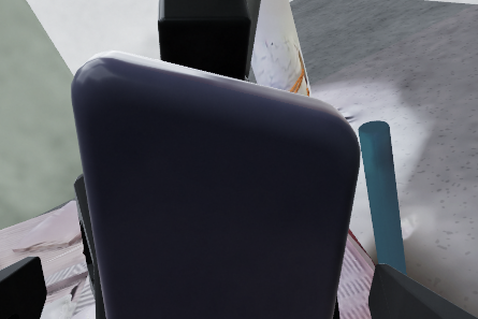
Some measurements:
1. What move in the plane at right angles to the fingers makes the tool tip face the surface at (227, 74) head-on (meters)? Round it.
right: 0.01 m, up: 0.03 m
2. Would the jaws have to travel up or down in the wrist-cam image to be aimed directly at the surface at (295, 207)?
up
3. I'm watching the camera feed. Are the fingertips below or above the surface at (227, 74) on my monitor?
below
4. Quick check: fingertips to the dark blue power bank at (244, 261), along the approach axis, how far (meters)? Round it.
approx. 0.01 m
